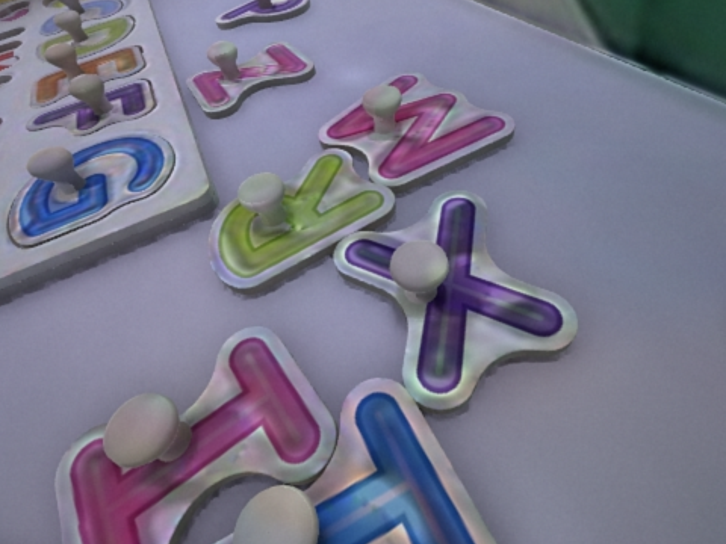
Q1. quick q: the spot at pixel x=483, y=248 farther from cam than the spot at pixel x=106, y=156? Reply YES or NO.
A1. NO

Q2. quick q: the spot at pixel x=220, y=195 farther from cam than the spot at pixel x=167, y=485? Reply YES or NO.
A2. YES

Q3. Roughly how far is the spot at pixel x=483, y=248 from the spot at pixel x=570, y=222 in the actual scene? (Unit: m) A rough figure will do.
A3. Measured in 3D, the distance from the spot at pixel x=483, y=248 to the spot at pixel x=570, y=222 is 0.02 m.

